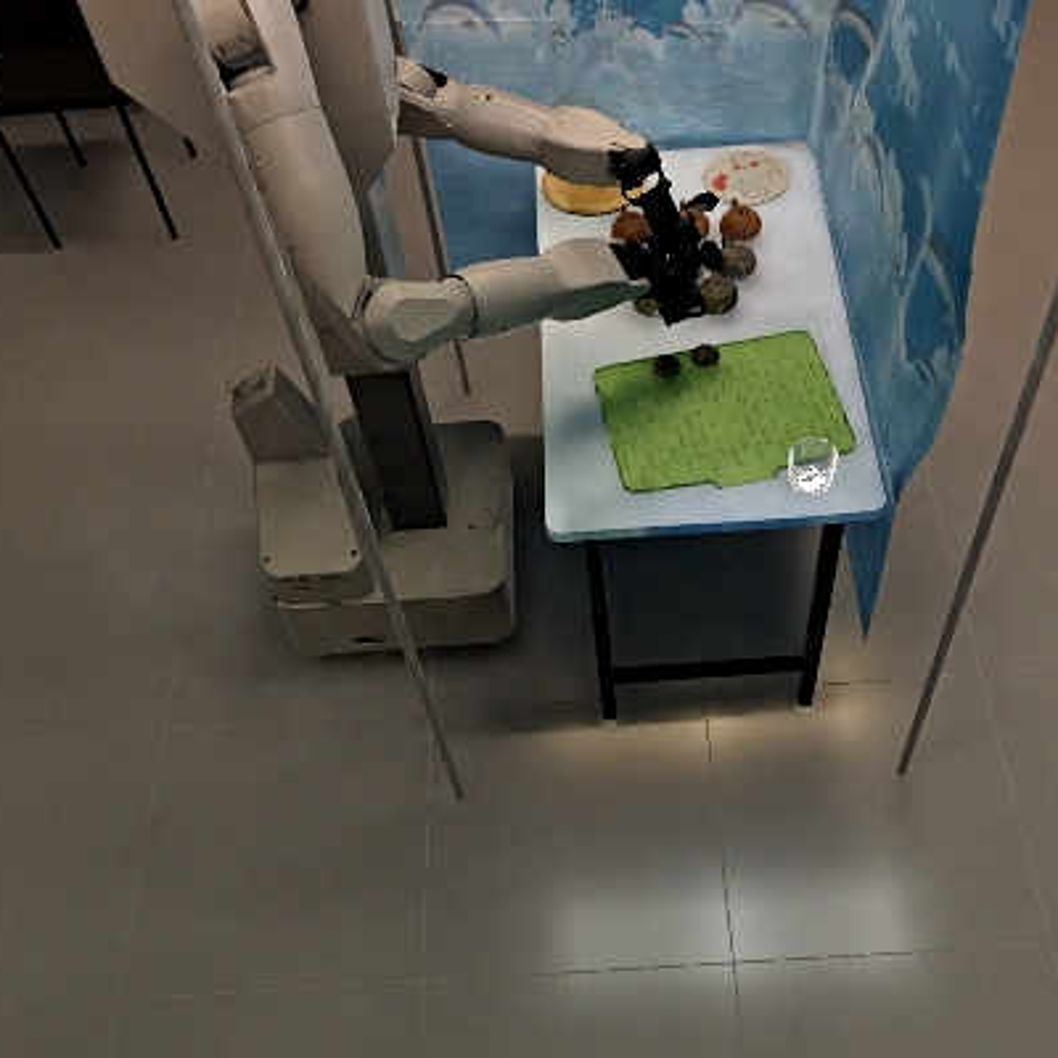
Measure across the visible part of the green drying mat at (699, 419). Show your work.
Physical span ≈ 40.5 cm
Edge pixels: (608, 437), (838, 394)
Span in the image = sqrt((838 - 608)^2 + (437 - 394)^2) = 234 px
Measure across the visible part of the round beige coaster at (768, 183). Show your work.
Physical span ≈ 17.8 cm
Edge pixels: (700, 178), (790, 178)
Span in the image = 790 - 700 = 90 px
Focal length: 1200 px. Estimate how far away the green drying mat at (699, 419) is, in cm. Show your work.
Distance = focal length * physical span / span in the image = 1200 * 40.5 / 234 = 207.7 cm
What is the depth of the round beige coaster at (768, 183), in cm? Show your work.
Distance = focal length * physical span / span in the image = 1200 * 17.8 / 90 = 237.3 cm
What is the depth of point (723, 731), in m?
2.574
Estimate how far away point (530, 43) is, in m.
2.309
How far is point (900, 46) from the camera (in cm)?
173.2
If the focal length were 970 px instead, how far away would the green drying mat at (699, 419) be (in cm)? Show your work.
Distance = focal length * physical span / span in the image = 970 * 40.5 / 234 = 167.9 cm
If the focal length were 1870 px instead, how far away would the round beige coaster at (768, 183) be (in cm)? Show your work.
Distance = focal length * physical span / span in the image = 1870 * 17.8 / 90 = 369.8 cm
